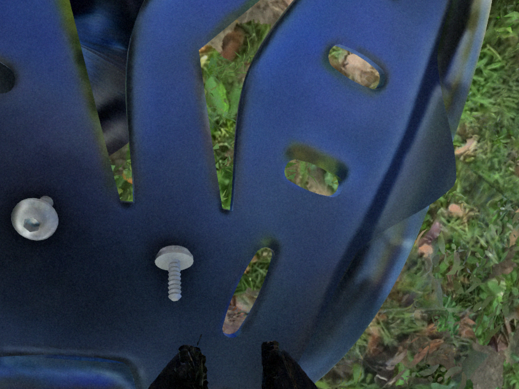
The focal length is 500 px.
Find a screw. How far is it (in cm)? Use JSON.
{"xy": [42, 216], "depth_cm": 12.3}
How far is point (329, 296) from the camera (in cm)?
17.4
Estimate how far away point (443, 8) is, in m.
0.165
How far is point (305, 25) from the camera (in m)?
0.151
